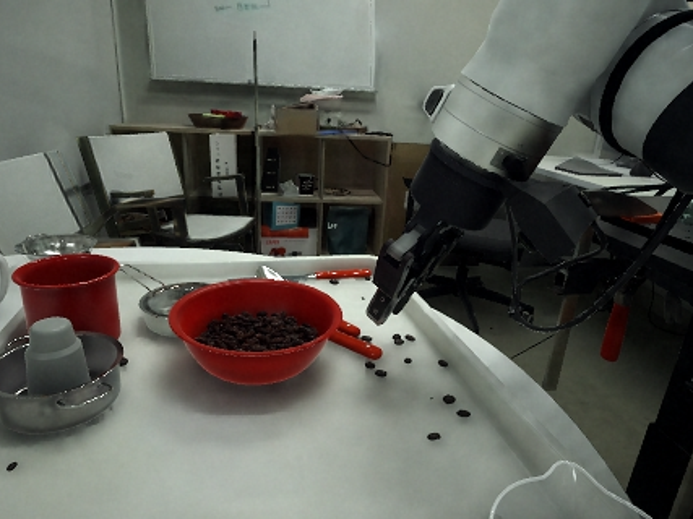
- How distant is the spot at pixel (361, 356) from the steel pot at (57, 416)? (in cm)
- A string stretched from the steel pot at (57, 416) to the spot at pixel (361, 356) would measure 27.3 cm.
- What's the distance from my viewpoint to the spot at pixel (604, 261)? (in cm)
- In this image, the depth of the spot at pixel (604, 261) is roughly 54.1 cm.
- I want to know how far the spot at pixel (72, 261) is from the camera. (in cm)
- The camera depth at the spot at pixel (72, 261) is 47.9 cm.
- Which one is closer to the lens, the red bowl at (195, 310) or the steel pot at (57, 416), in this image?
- The red bowl at (195, 310) and the steel pot at (57, 416) differ in depth, and the closer of them is the steel pot.
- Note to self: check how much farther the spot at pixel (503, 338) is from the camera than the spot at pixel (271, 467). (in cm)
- Depth-wise, the spot at pixel (503, 338) exceeds the spot at pixel (271, 467) by 175.2 cm.
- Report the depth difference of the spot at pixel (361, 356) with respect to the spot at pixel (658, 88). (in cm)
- Compared with the spot at pixel (658, 88), the spot at pixel (361, 356) is farther from the lens by 19.3 cm.
